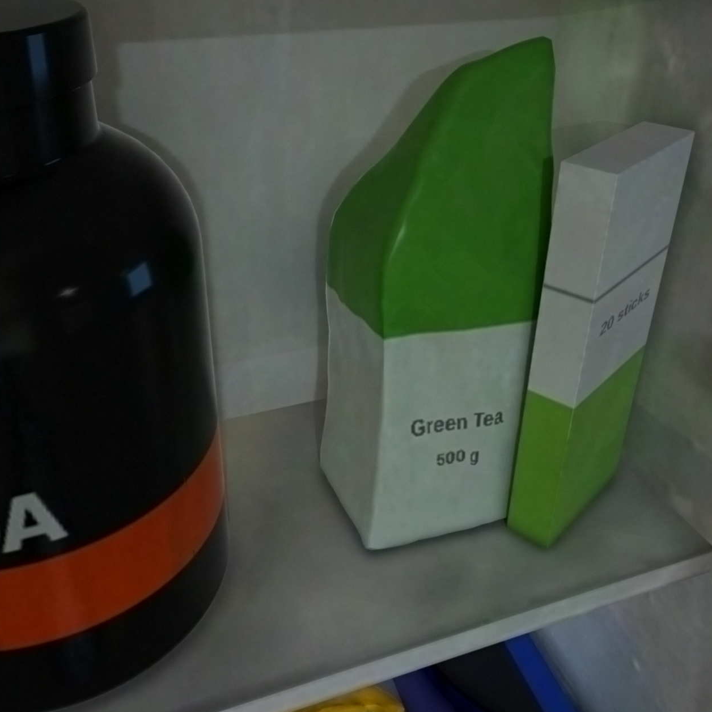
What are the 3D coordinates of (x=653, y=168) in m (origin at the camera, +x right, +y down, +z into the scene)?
(0.141, -0.089, 0.386)

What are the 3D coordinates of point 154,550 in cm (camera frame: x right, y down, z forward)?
(-9.0, 8.7, 36.5)

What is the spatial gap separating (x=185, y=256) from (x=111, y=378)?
0.199ft

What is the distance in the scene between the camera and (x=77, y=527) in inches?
12.96

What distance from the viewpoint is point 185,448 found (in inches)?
14.31

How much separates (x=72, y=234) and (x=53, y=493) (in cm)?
10.1

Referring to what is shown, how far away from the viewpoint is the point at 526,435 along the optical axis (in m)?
0.450

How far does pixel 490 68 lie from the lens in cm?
38.4

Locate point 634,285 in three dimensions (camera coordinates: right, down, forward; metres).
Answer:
(0.146, -0.037, 0.426)

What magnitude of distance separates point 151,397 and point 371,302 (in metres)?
0.127

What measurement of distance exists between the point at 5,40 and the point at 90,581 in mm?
214

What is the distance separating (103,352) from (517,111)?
22.6cm

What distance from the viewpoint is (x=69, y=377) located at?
297 millimetres

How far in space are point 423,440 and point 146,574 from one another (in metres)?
0.161

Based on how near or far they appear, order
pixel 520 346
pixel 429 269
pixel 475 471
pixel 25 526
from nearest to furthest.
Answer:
pixel 25 526 < pixel 429 269 < pixel 520 346 < pixel 475 471

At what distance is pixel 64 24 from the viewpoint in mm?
291

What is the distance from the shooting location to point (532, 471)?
1.502 feet

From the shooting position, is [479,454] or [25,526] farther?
[479,454]

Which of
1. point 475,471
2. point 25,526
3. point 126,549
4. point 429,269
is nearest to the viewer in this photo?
point 25,526

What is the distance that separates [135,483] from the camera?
340mm

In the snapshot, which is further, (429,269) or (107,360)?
(429,269)

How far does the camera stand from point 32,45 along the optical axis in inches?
10.98

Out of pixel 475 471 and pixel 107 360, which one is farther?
pixel 475 471
